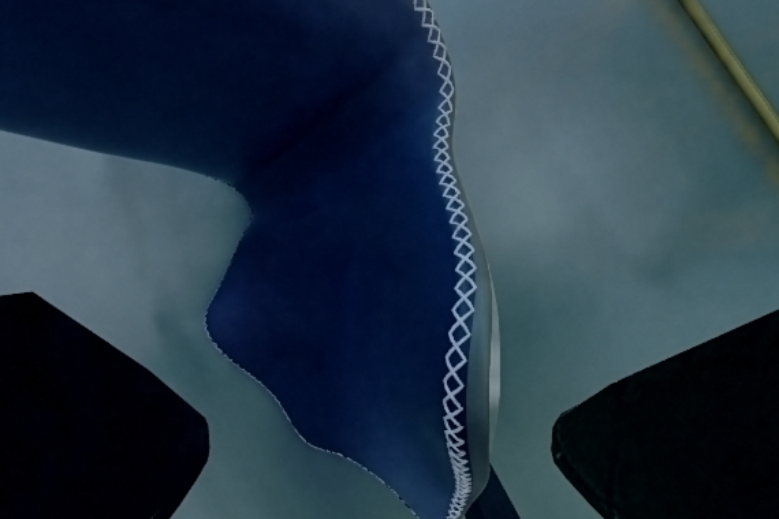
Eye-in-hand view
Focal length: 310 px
Query: to get to the surface at [278, 168], which way does the gripper go and how far on each axis
Give it in centimeters.
Result: 9.9 centimeters to the left, then 14.8 centimeters up, then 33.7 centimeters forward
Query: From this vantage point, how far off is the surface at [444, 338]? Give it in centimeters.
Result: About 15.5 centimeters
Query: Advance the TCP 20 centimeters along its approach direction: would it remain short of the surface at [239, 316]? (yes/no)
Result: Yes
Query: how far is the surface at [239, 316] off the gripper centerline, left or right? Give it in centimeters.
Result: 17.7 centimeters to the left
